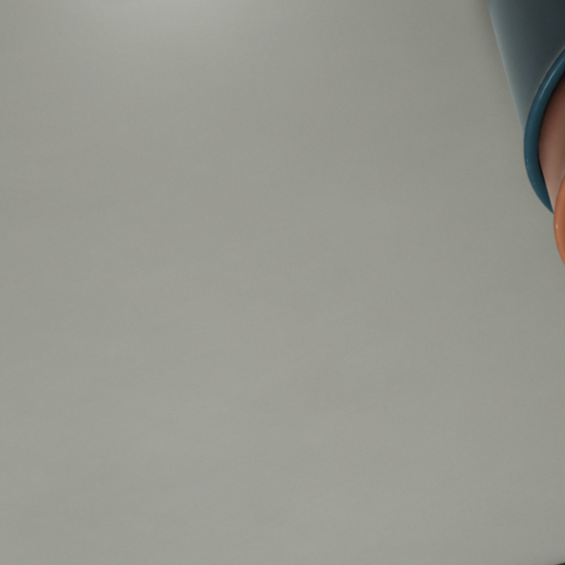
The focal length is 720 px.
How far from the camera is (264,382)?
21.4 centimetres

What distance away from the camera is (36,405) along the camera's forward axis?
22.1cm

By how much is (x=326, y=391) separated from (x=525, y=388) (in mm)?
60

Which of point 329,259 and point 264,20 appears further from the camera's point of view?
point 329,259

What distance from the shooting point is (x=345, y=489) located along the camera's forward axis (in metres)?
0.253

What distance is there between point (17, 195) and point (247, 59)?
0.064 m

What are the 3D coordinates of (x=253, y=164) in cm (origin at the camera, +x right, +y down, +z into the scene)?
(-0.7, -2.7, 16.3)

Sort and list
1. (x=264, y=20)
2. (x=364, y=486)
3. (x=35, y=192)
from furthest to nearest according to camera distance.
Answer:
(x=364, y=486) → (x=35, y=192) → (x=264, y=20)

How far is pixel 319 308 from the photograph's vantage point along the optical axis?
0.193m

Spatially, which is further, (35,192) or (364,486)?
(364,486)

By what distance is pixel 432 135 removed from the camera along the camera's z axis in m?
0.158

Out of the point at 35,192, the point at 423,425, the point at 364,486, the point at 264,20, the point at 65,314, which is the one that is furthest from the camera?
the point at 364,486

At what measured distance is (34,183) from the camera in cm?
16.6

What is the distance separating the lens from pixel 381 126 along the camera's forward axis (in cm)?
15.7

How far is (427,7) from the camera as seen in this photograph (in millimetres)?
140

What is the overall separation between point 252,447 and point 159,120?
0.121 meters

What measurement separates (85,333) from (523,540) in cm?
18.8

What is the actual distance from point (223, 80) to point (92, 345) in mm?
90

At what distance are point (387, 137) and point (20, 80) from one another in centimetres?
7.8

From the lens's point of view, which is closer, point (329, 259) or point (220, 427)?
point (329, 259)

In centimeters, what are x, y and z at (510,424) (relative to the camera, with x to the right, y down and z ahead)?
(7.2, 4.5, 22.8)

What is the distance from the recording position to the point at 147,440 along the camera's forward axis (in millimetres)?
233

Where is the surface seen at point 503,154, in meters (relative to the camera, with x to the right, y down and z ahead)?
(0.049, -0.028, 0.162)
